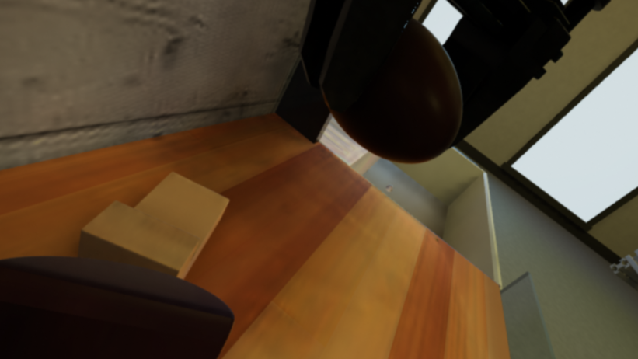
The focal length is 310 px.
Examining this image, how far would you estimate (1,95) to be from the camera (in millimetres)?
107

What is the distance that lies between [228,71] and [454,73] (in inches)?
5.79

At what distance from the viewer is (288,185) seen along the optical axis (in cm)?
20.8

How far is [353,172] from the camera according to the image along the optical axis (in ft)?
0.895

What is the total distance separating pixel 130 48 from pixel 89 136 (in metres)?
0.044

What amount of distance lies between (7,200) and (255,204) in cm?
9.8

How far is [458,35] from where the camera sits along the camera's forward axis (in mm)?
103

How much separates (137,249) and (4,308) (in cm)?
6.0

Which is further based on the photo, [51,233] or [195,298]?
[51,233]

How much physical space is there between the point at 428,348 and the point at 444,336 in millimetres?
19

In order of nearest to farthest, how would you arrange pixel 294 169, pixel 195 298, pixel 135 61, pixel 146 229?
pixel 195 298 < pixel 146 229 < pixel 135 61 < pixel 294 169

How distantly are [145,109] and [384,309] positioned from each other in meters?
0.162

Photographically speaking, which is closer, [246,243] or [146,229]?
[146,229]

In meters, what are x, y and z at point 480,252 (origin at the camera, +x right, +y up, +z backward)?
(0.174, -0.080, -0.321)

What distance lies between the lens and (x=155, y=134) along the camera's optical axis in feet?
0.584

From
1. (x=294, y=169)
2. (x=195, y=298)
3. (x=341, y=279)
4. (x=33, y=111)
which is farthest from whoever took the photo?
(x=294, y=169)

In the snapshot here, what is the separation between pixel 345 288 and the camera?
162 millimetres

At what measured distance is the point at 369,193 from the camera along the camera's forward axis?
25.7cm

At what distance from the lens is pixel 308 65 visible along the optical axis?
0.306ft

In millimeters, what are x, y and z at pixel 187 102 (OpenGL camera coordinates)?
(-75, 43, -182)

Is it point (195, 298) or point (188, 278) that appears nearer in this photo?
point (195, 298)

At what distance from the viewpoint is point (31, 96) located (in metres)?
0.114

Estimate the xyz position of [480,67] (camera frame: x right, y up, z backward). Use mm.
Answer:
(50, 34, -94)
